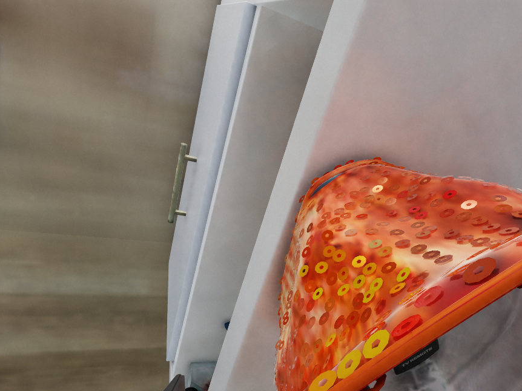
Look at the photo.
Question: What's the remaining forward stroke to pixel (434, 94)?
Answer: 49 mm.

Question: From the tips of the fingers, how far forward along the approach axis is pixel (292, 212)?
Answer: 53 mm.

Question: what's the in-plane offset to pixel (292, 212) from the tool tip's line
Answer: 10 mm right / 63 mm up.

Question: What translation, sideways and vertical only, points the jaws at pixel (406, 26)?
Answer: 56 mm right / 143 mm up.

